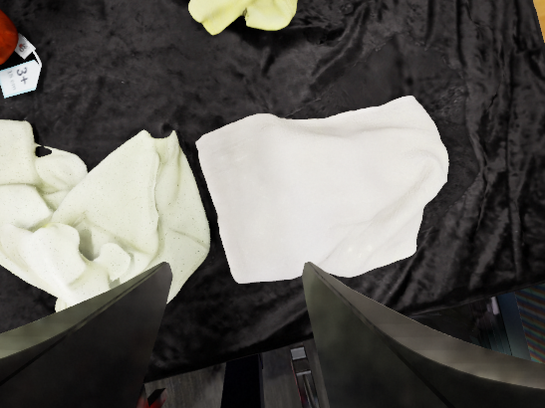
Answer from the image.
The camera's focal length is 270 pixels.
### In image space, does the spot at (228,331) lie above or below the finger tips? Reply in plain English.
In the photo, the spot at (228,331) is below the finger tips.

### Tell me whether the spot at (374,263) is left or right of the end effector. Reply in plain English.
With respect to the fingers, the spot at (374,263) is located on the right.

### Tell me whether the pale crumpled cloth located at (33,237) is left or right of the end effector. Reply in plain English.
With respect to the fingers, the pale crumpled cloth located at (33,237) is located on the left.

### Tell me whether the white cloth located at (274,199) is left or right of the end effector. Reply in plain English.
With respect to the fingers, the white cloth located at (274,199) is located on the right.

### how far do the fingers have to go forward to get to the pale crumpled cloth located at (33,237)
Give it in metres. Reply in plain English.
Along where the gripper points, the separation between its tips and the pale crumpled cloth located at (33,237) is 0.090 m.

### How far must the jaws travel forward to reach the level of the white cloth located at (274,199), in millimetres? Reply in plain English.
Depth-wise, along the approach, the white cloth located at (274,199) lies in front of the fingers by 146 mm.

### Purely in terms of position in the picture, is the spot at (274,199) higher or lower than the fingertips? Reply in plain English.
The spot at (274,199) is higher in the picture.

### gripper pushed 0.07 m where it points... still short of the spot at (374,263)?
Yes

